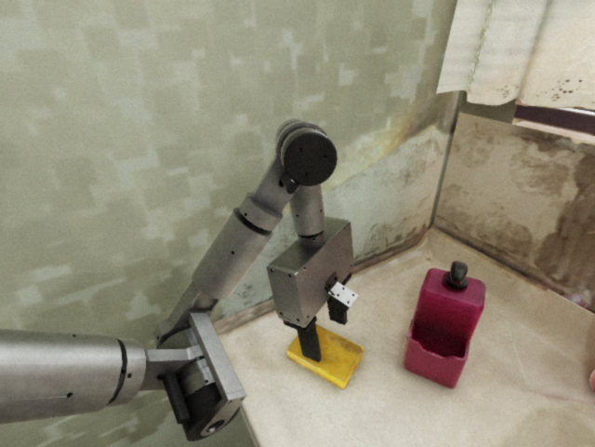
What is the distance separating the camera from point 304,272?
0.40m

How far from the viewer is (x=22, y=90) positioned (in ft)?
1.03

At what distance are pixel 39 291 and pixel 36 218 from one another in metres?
0.10

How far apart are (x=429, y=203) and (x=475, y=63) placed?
30.1 cm

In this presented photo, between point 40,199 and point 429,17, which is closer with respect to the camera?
point 40,199

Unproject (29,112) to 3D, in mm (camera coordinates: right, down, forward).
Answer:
(-260, -108, 323)

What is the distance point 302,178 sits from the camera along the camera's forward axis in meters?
0.32

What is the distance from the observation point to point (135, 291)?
1.531 feet

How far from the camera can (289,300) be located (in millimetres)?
409

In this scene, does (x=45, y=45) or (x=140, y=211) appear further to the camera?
(x=140, y=211)

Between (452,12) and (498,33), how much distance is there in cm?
11.5

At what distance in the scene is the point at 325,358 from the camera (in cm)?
52.1

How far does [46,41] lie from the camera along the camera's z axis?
0.31 m

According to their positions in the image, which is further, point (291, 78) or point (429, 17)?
point (429, 17)

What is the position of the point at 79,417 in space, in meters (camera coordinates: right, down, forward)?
(-0.339, 0.301, 0.518)

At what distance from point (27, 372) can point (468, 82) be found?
0.63 metres

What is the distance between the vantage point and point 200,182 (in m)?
0.44

